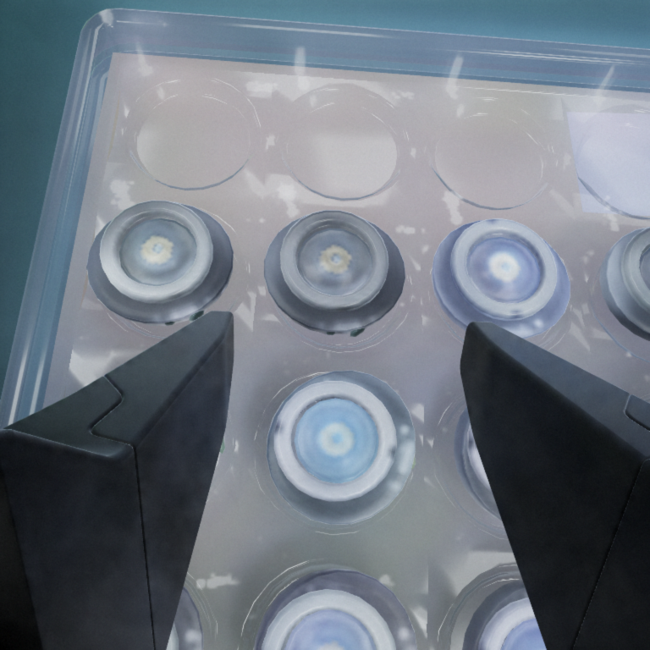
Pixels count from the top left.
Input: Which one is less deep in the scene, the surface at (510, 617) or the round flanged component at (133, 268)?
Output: surface at (510, 617)
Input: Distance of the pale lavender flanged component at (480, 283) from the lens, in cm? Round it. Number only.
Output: 17
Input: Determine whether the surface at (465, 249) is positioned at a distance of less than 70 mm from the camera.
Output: No
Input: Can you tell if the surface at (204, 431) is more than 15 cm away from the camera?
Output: No
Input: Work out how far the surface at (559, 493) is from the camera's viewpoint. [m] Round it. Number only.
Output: 0.08
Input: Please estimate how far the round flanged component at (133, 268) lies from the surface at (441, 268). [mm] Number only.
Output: 84
